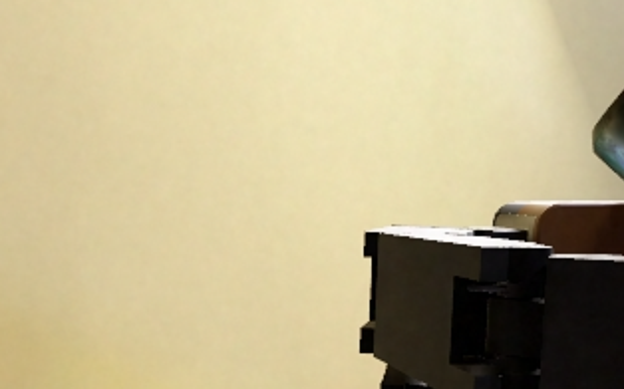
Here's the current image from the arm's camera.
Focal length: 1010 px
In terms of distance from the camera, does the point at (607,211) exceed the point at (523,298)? yes
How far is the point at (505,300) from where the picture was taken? about 0.152 metres
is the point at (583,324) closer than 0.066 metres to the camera no
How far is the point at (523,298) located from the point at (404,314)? about 0.032 metres
